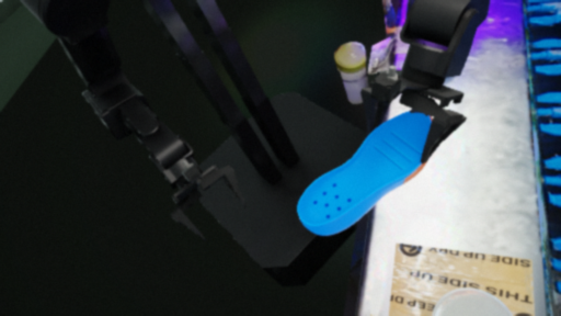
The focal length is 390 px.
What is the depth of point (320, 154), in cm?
145.3
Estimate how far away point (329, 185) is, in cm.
55.6
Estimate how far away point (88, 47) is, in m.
0.738
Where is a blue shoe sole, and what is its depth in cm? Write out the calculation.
Position in the image: (387, 145)
Opposite edges: (355, 154), (386, 195)
Size in the image = sqrt((386 - 355)^2 + (195 - 154)^2) = 51 px
True size: about 7.3 cm
Distance from the camera = focal length * true size / size in the image = 390 * 7.3 / 51 = 55.8 cm
